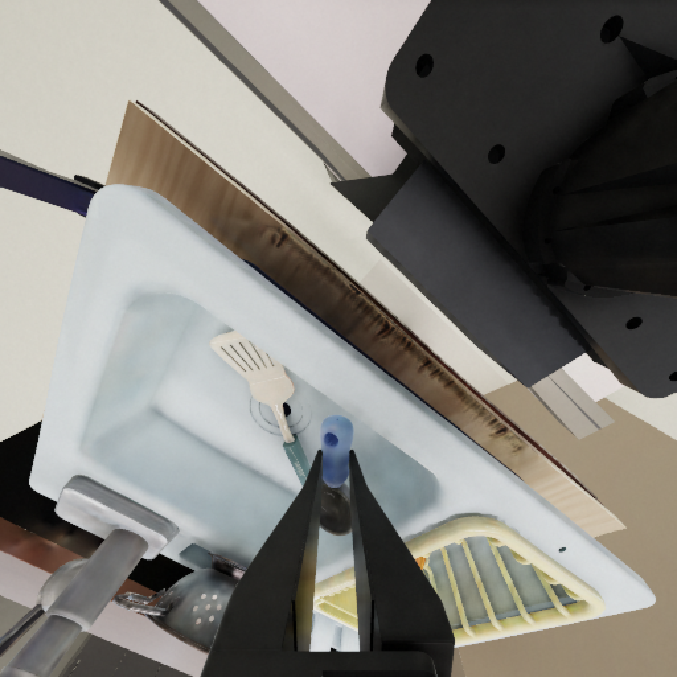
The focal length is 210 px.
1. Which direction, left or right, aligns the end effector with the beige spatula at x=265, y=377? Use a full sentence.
For alignment with the beige spatula, the direction of travel is left.
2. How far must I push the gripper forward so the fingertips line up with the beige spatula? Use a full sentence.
The beige spatula lies ahead of the gripper tips, along the gripper axis, by 46 mm.
